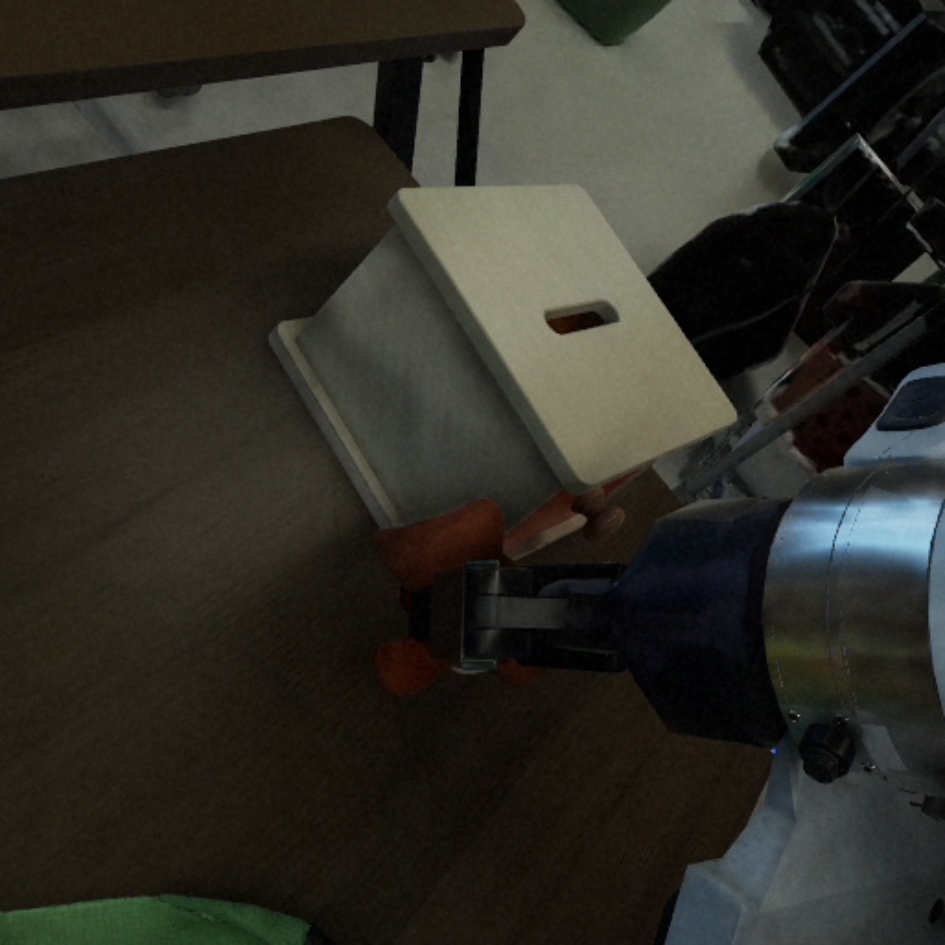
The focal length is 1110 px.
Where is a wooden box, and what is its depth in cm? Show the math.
Pixel: (481, 365)
Edges: (392, 227), (605, 537)
Size in pixels = √((605 - 392)² + (537 - 227)²) = 376 px
Actual size ≈ 17.1 cm
Depth = focal length × actual size / size in pixels = 1110 × 17.1 / 376 = 50.5 cm
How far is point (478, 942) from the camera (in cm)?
41.8
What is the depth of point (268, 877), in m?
0.38
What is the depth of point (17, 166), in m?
1.43
